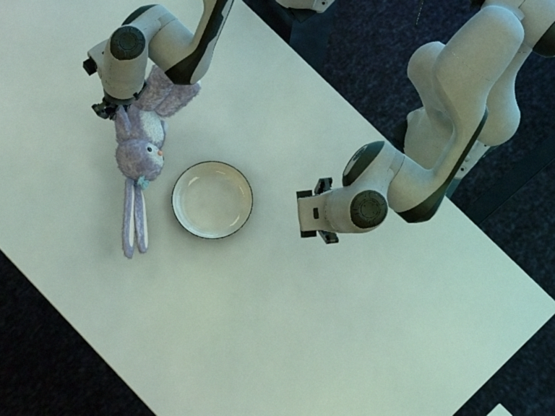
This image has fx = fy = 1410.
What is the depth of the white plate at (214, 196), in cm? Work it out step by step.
Actual size ≈ 17.8 cm
Opposite edges: (184, 228), (240, 171)
Size in the image = √((240 − 184)² + (228 − 171)²) = 80 px
Depth = focal length × actual size / size in the image = 1410 × 17.8 / 80 = 313.7 cm
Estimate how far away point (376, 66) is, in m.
4.03
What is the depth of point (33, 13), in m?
3.26
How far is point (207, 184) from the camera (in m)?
3.14
